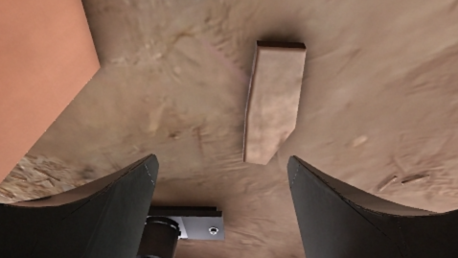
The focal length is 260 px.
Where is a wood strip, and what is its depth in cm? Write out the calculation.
Location: (278, 113)
Edge pixels: (247, 98), (297, 105)
Size in pixels = sqrt((297 - 247)**2 + (105 - 98)**2) = 50 px
Actual size ~ 5.3 cm
Depth = focal length * actual size / size in pixels = 260 * 5.3 / 50 = 27.6 cm
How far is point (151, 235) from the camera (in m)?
0.391
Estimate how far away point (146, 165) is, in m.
0.132
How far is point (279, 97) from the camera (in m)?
0.262
